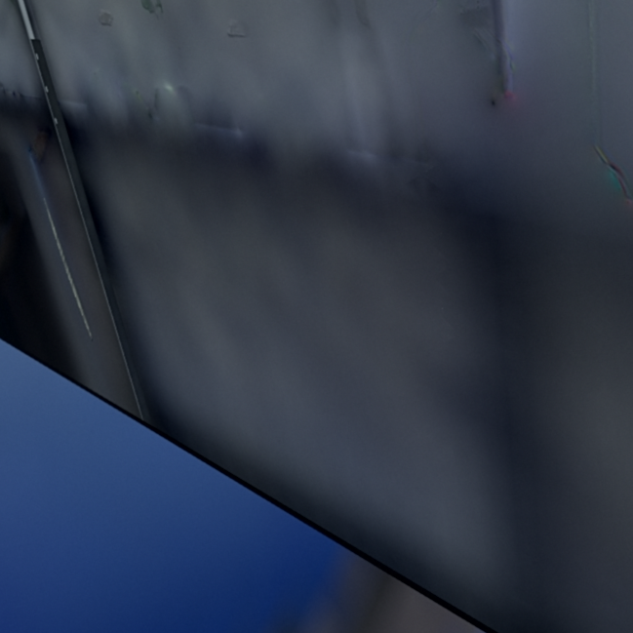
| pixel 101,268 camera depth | 6.9 ft. |
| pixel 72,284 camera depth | 7.4 ft. |
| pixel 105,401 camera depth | 7.9 ft. |
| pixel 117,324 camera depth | 7.1 ft. |
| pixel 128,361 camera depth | 7.2 ft. |
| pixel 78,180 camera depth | 6.6 ft. |
